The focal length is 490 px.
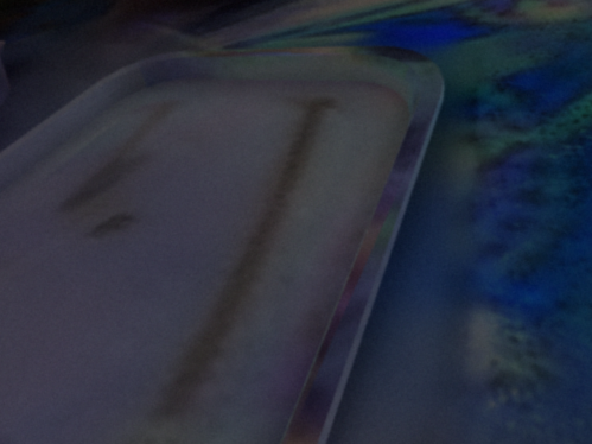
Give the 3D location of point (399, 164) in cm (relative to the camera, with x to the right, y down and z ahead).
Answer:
(2.2, -1.3, 10.5)

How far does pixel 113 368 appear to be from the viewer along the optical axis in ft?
0.31

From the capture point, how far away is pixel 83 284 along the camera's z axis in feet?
0.37

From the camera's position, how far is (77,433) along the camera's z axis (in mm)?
86

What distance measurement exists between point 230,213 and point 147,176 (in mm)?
35

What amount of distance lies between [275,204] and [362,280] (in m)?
0.04

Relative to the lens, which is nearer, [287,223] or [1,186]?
[287,223]

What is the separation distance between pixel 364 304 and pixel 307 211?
1.29 inches

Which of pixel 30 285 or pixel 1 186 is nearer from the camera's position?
pixel 30 285

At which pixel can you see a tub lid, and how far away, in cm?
(140, 321), 10.0 cm

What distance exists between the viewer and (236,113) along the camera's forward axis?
0.488 ft

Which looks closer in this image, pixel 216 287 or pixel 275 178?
pixel 216 287

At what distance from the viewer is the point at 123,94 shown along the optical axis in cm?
18.3

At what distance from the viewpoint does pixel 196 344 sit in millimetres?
92

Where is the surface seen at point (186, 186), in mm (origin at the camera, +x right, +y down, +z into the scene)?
(-28, -10, 128)

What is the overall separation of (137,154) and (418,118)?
0.08 m

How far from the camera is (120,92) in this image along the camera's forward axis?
7.17 inches

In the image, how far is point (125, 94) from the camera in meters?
0.18
